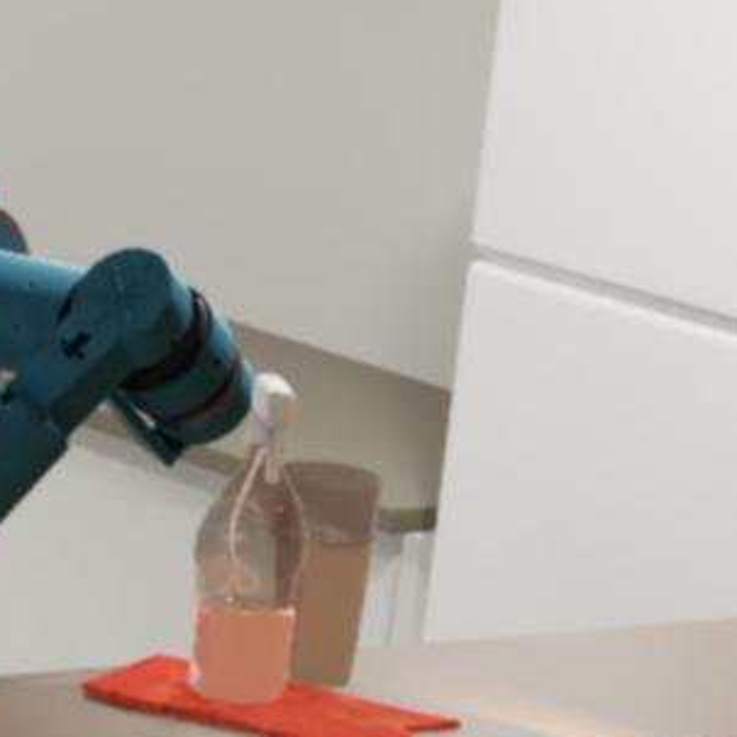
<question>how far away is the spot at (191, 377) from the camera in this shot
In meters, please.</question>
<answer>4.32 m</answer>
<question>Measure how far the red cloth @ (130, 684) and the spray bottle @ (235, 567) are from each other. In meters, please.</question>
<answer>0.13 m</answer>
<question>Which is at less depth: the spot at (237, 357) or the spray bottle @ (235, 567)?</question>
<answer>The spray bottle @ (235, 567)</answer>
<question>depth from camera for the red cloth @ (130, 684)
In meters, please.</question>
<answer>3.85 m</answer>
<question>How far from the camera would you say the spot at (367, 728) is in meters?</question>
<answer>3.81 m</answer>
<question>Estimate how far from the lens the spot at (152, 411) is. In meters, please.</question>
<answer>4.35 m</answer>
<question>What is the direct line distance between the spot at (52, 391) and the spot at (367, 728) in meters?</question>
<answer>0.58 m</answer>
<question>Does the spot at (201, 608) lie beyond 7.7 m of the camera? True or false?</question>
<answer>False</answer>
